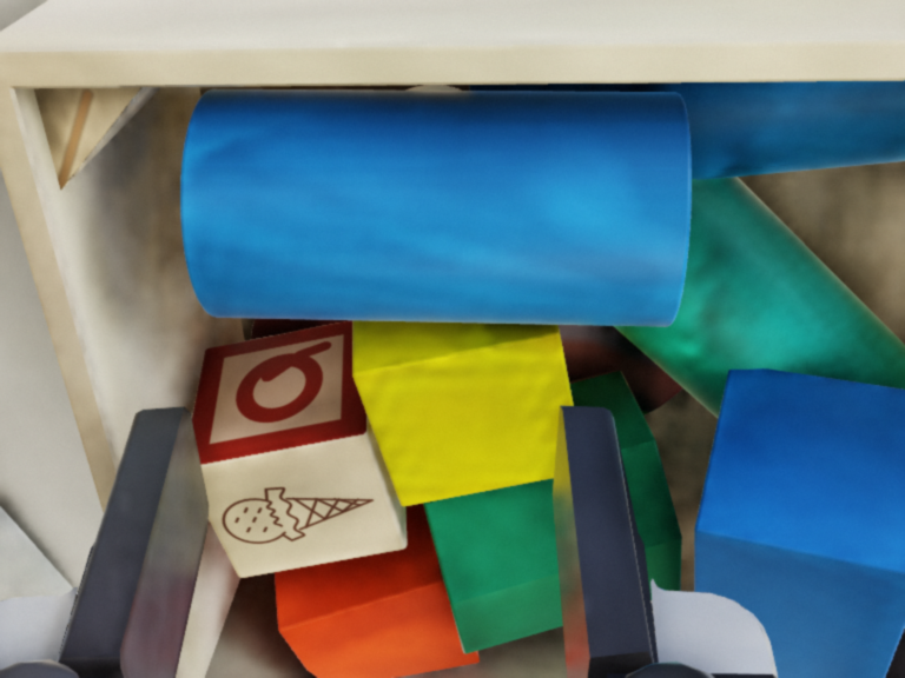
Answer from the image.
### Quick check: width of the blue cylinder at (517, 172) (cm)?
Around 2.8 cm

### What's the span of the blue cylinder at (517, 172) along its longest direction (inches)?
Around 2.3 in

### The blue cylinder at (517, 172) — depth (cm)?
Around 12.0 cm

